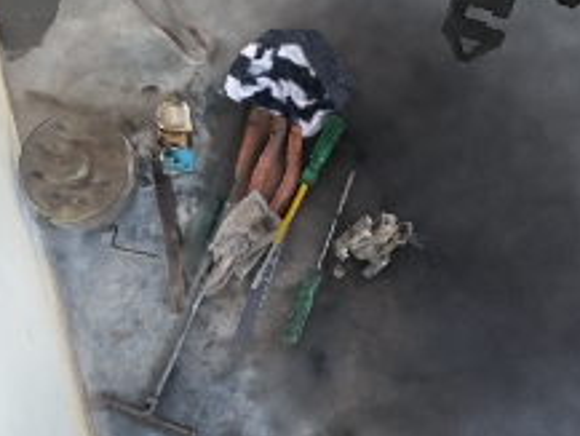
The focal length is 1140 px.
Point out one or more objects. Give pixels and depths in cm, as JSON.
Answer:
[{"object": "grey metal saw blade", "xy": [255, 300], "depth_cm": 147.2}]

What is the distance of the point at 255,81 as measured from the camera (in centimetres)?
152.6

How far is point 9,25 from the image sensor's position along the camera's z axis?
1.641m

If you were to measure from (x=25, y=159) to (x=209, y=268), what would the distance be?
29.0 cm

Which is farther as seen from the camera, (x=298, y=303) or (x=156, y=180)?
(x=156, y=180)

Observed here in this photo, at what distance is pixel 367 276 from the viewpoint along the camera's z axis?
1.459 metres

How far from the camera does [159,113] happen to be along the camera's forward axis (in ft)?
4.991

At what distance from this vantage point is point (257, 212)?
1469mm

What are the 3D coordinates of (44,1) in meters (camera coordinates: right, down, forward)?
(-0.355, -0.313, 1.642)

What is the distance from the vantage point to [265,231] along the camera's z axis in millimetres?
1459

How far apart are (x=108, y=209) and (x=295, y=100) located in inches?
11.22

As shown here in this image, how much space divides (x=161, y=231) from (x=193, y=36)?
27.9 cm

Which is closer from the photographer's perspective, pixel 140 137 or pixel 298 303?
pixel 298 303

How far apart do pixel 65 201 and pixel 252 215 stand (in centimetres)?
24.6

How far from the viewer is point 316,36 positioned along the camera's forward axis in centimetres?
151.6

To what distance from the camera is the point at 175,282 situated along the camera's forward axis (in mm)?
1495

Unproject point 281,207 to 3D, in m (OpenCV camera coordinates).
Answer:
(-0.011, -0.014, 1.487)
